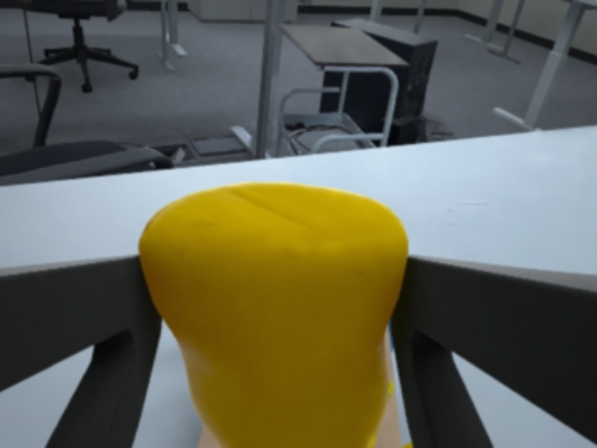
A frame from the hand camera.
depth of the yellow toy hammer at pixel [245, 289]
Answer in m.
approx. 0.066m
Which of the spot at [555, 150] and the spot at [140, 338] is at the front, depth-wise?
the spot at [140, 338]
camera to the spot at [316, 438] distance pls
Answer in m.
approx. 0.082m
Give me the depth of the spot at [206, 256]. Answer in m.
approx. 0.066m
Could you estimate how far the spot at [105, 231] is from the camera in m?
approx. 0.418m
